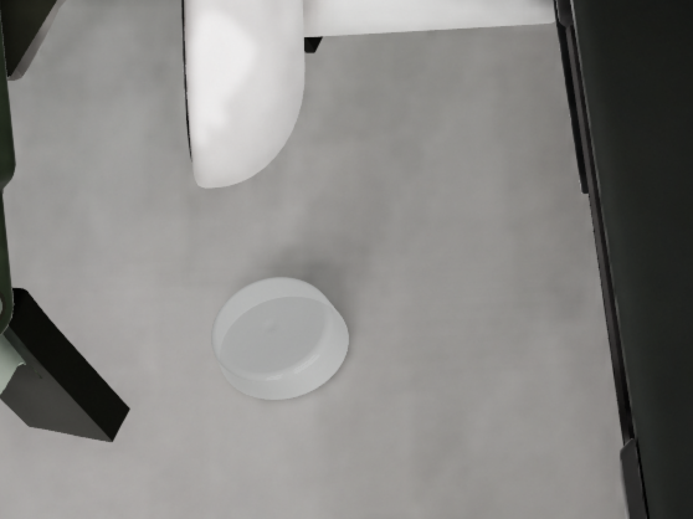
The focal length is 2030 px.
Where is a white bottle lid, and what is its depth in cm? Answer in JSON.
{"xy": [309, 344], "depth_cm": 41.6}
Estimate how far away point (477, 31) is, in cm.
46.4
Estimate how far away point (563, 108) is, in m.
0.44
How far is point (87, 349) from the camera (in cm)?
44.7
